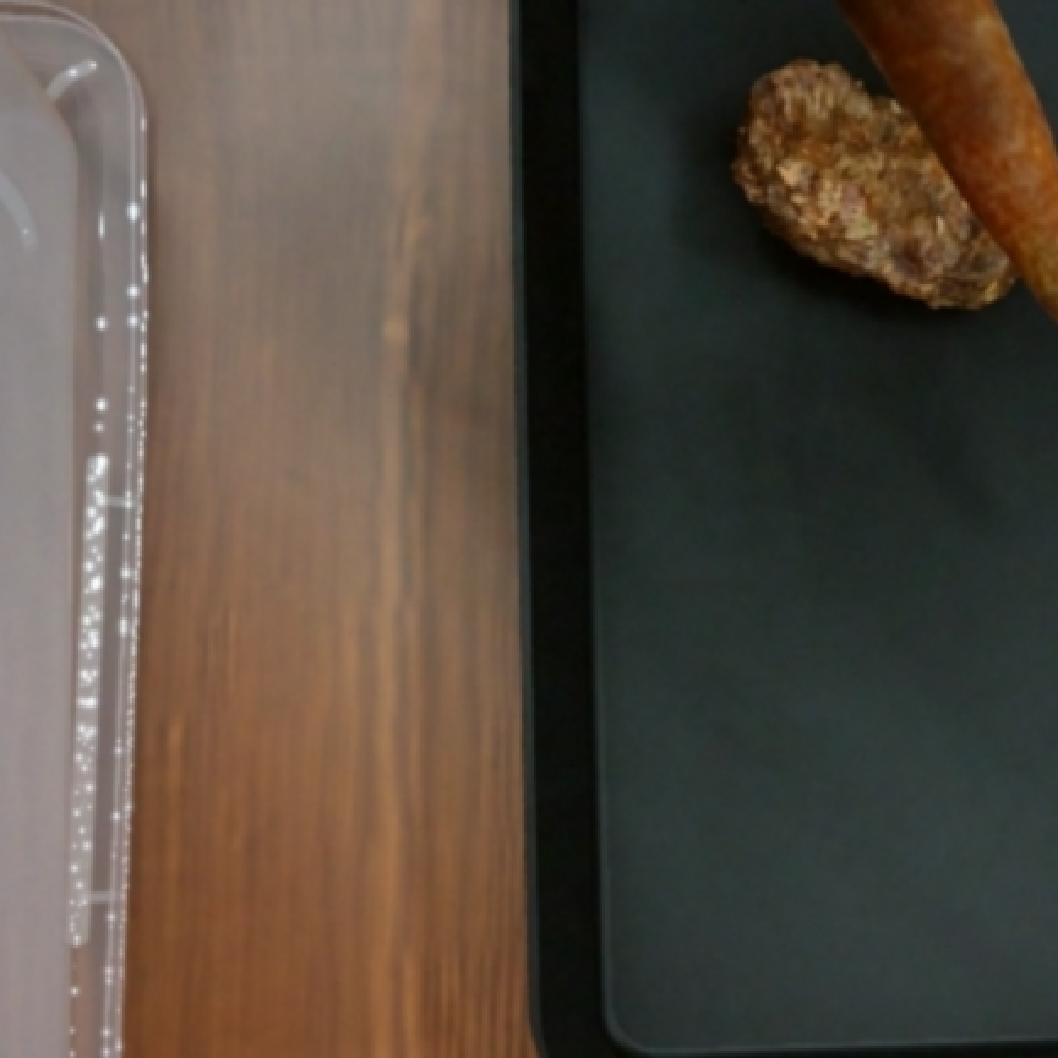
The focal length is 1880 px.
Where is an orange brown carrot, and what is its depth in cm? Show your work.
Position in the image: (988, 108)
Edges: (950, 176), (1043, 116)
Apparent span = √((1043 - 950)² + (176 - 116)²) = 111 px
Physical span ≈ 1.7 cm
Depth = focal length · physical span / apparent span = 1880 · 1.7 / 111 = 28.8 cm
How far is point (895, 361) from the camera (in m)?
0.424
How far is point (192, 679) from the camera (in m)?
0.419
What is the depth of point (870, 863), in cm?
40.7
